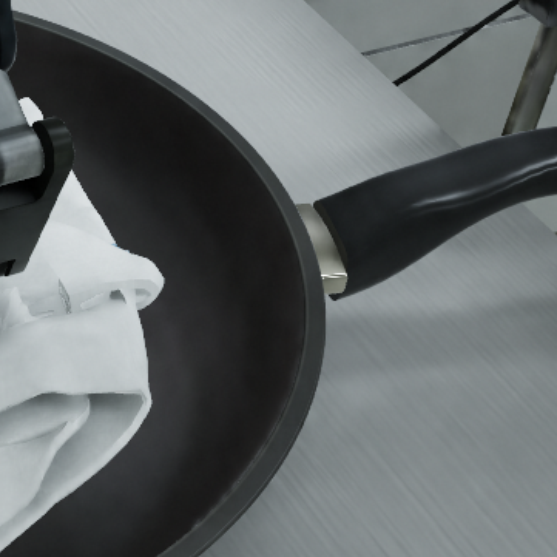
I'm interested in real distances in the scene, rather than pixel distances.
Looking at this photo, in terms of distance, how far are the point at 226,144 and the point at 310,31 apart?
0.191 m

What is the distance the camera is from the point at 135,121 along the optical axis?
519 mm

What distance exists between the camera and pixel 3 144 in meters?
0.281

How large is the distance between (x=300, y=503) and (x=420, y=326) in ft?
0.341

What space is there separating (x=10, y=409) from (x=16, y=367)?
0.042 ft

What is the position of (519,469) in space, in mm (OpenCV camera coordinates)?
(82, 66, 476)

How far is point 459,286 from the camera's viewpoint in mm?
543

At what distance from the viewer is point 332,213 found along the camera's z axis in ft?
1.570

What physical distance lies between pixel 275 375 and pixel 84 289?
0.246ft

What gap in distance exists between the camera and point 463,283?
1.788 ft

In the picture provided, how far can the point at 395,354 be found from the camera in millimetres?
508

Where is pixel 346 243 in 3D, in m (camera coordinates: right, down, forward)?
(0.023, -0.012, 0.468)

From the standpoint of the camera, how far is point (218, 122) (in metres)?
0.496

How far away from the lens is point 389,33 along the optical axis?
1.473m

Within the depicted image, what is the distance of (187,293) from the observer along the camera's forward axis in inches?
19.48

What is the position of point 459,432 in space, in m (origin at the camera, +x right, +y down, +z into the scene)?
(0.063, 0.054, 0.484)
